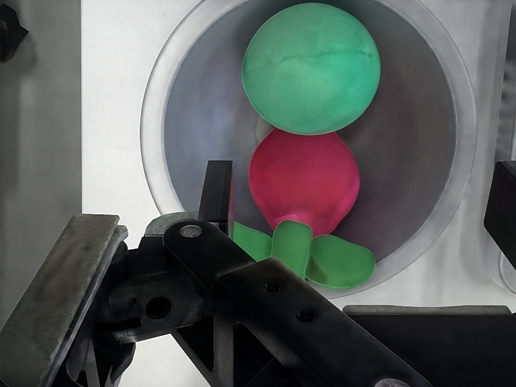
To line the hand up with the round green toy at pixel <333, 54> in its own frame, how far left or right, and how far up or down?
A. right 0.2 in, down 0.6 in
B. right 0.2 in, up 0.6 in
B.
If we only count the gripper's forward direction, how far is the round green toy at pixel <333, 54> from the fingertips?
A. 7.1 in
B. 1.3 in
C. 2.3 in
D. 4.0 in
D.
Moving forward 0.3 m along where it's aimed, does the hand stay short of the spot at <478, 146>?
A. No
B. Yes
A.
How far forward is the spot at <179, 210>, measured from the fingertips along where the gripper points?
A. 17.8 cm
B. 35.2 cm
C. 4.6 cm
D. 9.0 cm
D.
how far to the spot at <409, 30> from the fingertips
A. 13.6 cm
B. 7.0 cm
A.
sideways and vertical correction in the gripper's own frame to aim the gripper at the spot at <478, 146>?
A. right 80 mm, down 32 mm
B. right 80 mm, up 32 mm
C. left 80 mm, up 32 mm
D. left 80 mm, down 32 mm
A.
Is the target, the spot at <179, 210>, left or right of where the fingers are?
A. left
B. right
A.
